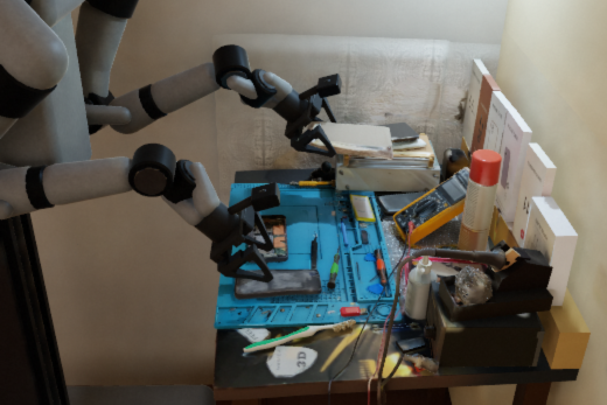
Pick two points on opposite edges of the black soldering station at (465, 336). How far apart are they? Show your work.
Real size ≈ 17.6 cm
Endpoints: (426, 324), (538, 359)
Size in the image = √((538 − 426)² + (359 − 324)²) = 117 px
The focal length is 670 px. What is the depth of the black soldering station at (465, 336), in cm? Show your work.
Distance from the camera = focal length × real size ÷ size in the image = 670 × 17.6 ÷ 117 = 100.8 cm
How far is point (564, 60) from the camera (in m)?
1.116
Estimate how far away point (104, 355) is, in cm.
183.3
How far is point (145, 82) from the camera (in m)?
1.474
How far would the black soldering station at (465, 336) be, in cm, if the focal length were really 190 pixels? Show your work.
Distance from the camera = focal length × real size ÷ size in the image = 190 × 17.6 ÷ 117 = 28.6 cm
